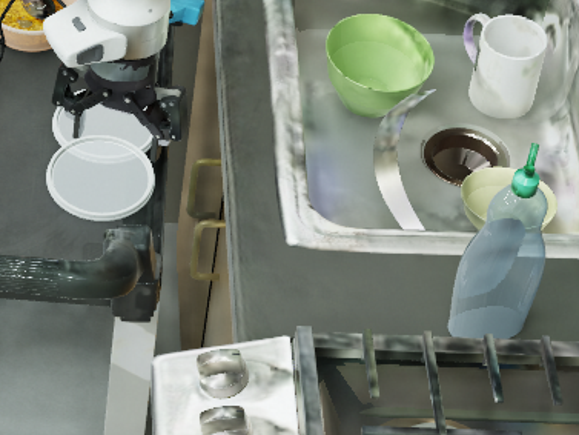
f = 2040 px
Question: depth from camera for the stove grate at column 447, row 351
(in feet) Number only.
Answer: 6.5

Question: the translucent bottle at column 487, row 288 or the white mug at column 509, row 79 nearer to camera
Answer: translucent bottle

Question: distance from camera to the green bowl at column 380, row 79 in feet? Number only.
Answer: 8.4

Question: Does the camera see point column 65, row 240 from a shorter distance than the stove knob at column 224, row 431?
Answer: no

